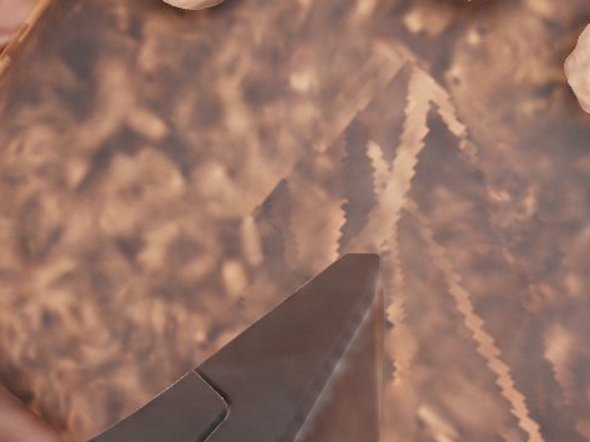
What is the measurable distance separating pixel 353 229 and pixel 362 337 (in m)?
0.14

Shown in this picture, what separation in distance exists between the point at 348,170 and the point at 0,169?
0.08 m

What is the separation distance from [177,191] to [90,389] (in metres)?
0.05

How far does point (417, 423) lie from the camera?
0.22 meters

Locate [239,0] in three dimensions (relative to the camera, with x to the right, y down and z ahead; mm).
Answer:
(-12, -49, 224)

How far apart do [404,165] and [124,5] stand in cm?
7.1

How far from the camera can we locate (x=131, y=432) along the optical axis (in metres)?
0.07

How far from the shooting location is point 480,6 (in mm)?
217

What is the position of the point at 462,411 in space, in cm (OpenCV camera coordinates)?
(3.7, 4.2, 21.7)

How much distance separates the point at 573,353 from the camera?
209 millimetres

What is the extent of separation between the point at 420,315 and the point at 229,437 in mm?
160

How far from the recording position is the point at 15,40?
0.759 ft

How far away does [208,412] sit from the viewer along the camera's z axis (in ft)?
0.23

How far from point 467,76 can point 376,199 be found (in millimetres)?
35

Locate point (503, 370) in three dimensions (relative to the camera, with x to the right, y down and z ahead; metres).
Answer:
(0.046, 0.033, 0.215)

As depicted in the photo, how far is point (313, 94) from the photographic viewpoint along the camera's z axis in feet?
0.74

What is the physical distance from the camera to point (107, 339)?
0.23 metres

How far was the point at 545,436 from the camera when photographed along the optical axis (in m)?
0.21
